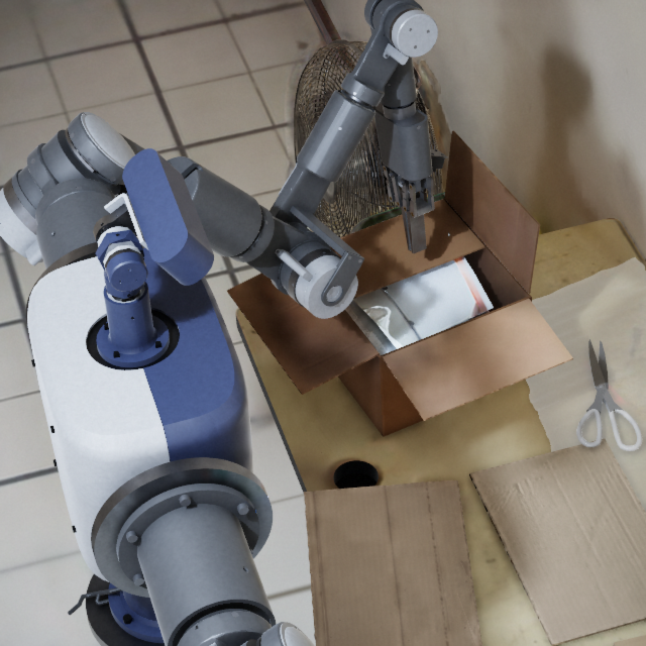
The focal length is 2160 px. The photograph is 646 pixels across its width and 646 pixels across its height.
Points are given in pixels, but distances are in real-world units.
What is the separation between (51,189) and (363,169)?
157.5 cm

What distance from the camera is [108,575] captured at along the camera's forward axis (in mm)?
2070

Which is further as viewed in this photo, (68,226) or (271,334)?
(271,334)

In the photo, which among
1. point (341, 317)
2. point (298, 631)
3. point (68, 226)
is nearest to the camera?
point (298, 631)

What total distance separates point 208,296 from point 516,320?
0.802 metres

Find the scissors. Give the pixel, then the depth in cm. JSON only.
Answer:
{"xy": [603, 387], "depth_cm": 296.1}

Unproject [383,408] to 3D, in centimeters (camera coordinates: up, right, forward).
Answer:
(-11.4, 8.0, 288.7)

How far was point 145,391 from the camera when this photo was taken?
2.057 m

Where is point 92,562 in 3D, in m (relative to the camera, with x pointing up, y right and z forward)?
(-0.242, -0.233, 2.183)

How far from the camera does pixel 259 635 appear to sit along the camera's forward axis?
1.930 m

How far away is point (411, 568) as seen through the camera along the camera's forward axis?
2748mm

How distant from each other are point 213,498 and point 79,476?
135mm

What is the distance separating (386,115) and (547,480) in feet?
1.723

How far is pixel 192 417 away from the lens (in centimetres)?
202.8

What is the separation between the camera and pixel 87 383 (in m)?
2.070

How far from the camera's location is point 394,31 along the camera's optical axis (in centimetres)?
263.5

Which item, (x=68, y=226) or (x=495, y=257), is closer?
(x=68, y=226)

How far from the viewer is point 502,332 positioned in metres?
2.851
